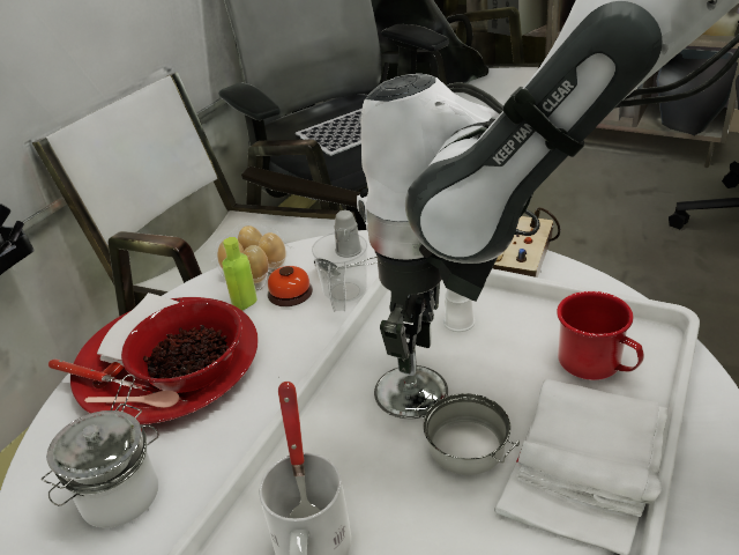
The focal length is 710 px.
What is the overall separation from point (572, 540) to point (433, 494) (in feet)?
0.497

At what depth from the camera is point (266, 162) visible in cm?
207.1

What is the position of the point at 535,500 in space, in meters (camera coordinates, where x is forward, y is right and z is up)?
(0.765, 0.178, -0.239)

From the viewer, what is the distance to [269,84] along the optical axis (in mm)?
2155

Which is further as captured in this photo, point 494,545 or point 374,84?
point 374,84

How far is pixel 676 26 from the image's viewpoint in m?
0.513

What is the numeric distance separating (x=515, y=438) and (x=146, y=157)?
135.3cm

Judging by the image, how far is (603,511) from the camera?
29.47 inches

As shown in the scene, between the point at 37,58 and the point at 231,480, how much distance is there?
1235 millimetres

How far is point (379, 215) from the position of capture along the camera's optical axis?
2.413 ft

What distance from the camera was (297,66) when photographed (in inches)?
86.89

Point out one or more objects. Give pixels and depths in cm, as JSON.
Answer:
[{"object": "orange desk bell", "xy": [289, 293], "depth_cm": 108.1}, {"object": "chair", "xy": [169, 158], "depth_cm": 189.9}, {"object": "white folded cloth", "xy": [606, 439], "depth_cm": 80.0}, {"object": "red-handled utensil", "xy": [296, 445], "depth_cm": 71.2}, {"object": "red bowl", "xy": [210, 313], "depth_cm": 101.9}, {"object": "silver pot", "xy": [450, 430], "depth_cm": 85.8}]

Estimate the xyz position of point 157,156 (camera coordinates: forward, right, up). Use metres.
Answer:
(1.873, -0.558, 0.318)

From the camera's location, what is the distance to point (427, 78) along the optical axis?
0.683 meters

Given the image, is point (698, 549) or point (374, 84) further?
point (374, 84)

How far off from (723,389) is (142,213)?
1.428m

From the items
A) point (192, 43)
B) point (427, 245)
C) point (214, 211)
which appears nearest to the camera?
point (427, 245)

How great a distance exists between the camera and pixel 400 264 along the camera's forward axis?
0.763 meters
